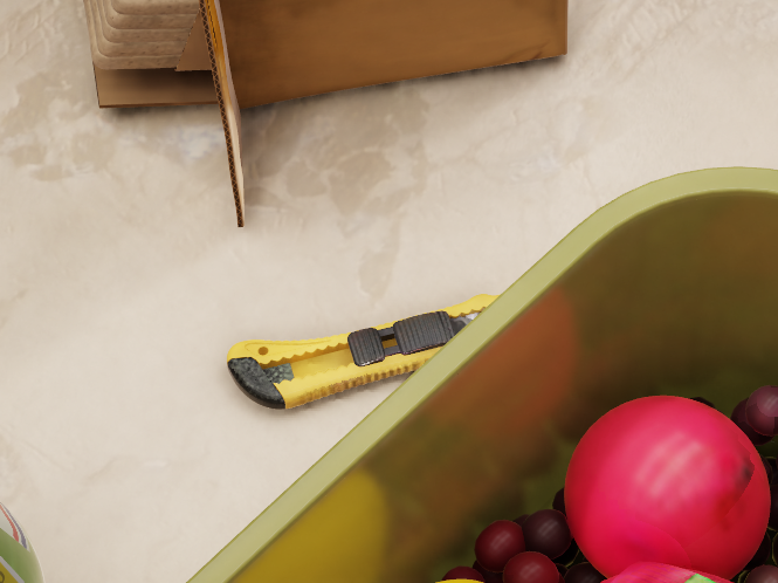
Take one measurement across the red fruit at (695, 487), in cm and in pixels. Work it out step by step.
True span ~ 7.2 cm
Opposite edges: (565, 485), (769, 489)
Span in the image = sqrt((769 - 565)**2 + (489 - 485)**2) = 204 px
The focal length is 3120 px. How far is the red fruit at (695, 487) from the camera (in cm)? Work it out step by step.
Distance from the camera = focal length * true span / span in the image = 3120 * 7.2 / 204 = 110.1 cm
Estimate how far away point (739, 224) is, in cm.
106.2
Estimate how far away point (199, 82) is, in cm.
124.4
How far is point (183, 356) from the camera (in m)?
1.197
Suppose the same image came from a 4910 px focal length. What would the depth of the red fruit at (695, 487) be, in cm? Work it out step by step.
Distance from the camera = focal length * true span / span in the image = 4910 * 7.2 / 204 = 173.3 cm
